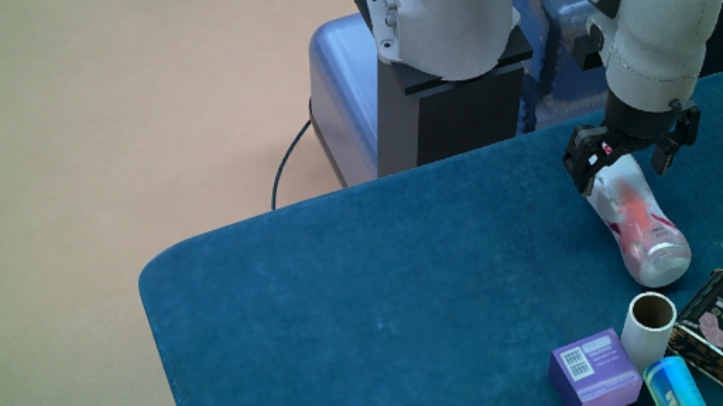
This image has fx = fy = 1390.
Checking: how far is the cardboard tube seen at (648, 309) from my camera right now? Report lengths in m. 1.41 meters
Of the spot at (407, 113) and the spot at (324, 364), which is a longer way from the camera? the spot at (407, 113)
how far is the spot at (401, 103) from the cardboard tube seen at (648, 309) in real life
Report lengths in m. 0.49 meters
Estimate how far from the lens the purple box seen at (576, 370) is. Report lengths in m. 1.40 meters
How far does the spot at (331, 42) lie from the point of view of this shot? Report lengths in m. 2.19 meters
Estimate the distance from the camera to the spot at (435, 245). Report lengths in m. 1.55 meters
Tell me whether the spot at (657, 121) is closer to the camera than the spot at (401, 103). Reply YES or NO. YES
